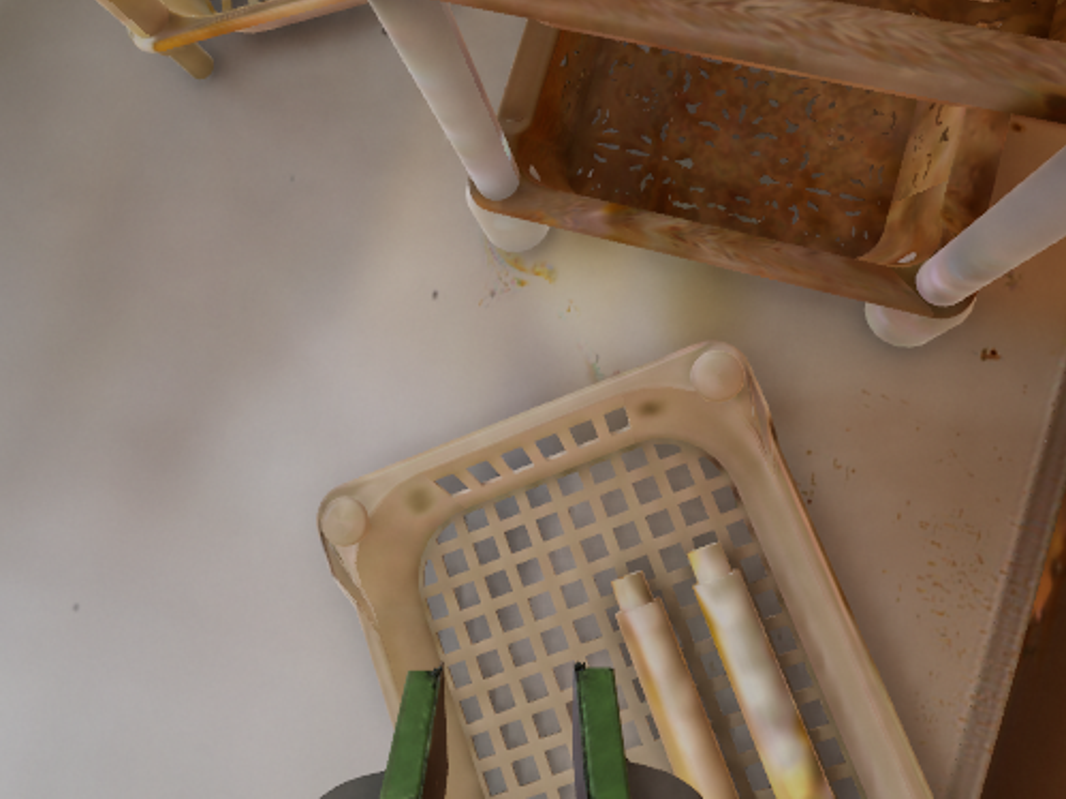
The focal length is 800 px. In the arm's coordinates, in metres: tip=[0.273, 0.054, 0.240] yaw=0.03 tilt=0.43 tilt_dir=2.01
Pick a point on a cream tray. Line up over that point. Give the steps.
Cream tray: pixel (392, 552)
Going straight down, the gripper lands at: (590, 605)
Offset right in the picture ≈ -0.078 m
Offset up in the picture ≈ 0.021 m
Picture right, in the arm's axes = (cos(yaw), sin(yaw)) = (cos(0.03), sin(0.03)) = (1.000, 0.030)
Picture up, in the arm's axes = (-sin(yaw), cos(yaw)) = (-0.030, 1.000)
Move = offset right × picture right + offset up × picture up = -0.078 × (1.000, 0.030) + 0.021 × (-0.030, 1.000) = (-0.079, 0.019) m
New position = tip + move = (0.273, 0.054) + (-0.079, 0.019) = (0.194, 0.073) m
Distance to move = √((-0.079)² + 0.019²) = 0.081 m
Lined up to begin with (within 0.02 m)? 0.081 ≥ 0.02, so no
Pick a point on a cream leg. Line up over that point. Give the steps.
Cream leg: pixel (691, 750)
Going straight down, the gripper lands at: (590, 605)
Offset right in the picture ≈ 0.038 m
Offset up in the picture ≈ -0.047 m
Picture right, in the arm's axes = (cos(yaw), sin(yaw)) = (cos(0.03), sin(0.03)) = (1.000, 0.030)
Picture up, in the arm's axes = (-sin(yaw), cos(yaw)) = (-0.030, 1.000)
Move = offset right × picture right + offset up × picture up = 0.038 × (1.000, 0.030) + (-0.047) × (-0.030, 1.000) = (0.039, -0.046) m
New position = tip + move = (0.273, 0.054) + (0.039, -0.046) = (0.312, 0.008) m
Distance to move = √(0.039² + (-0.046)²) = 0.060 m
Lined up to begin with (within 0.02 m)? 0.060 ≥ 0.02, so no
